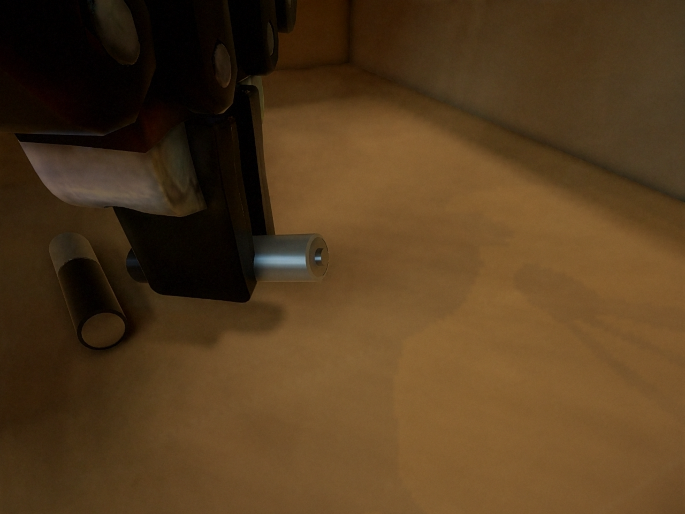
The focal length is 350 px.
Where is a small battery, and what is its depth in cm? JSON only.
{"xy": [289, 263], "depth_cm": 7.1}
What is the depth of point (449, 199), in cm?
14.6
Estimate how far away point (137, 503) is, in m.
0.06
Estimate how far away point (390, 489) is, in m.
0.07
